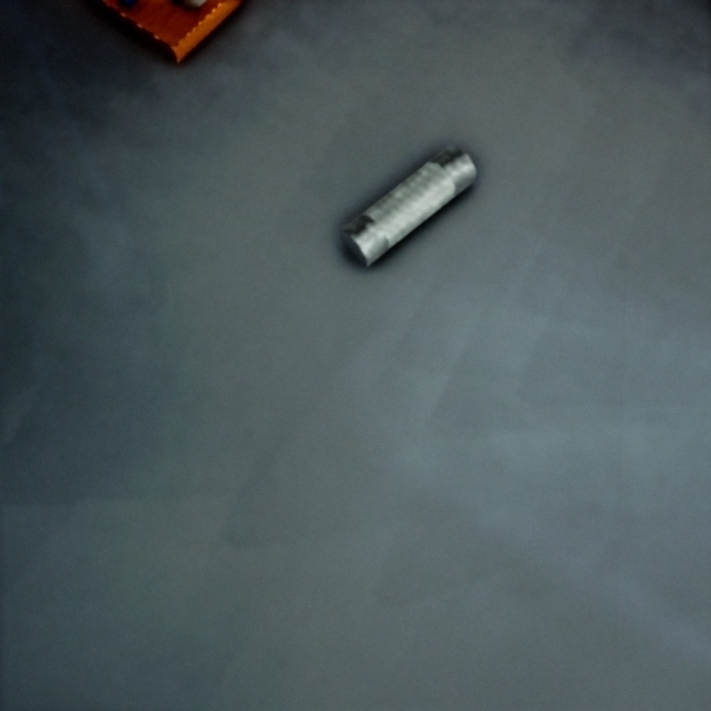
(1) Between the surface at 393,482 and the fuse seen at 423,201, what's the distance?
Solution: 9.3cm
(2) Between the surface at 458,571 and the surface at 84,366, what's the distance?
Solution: 13.8cm
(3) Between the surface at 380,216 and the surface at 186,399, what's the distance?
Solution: 8.8cm
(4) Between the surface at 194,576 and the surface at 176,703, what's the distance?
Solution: 3.5cm
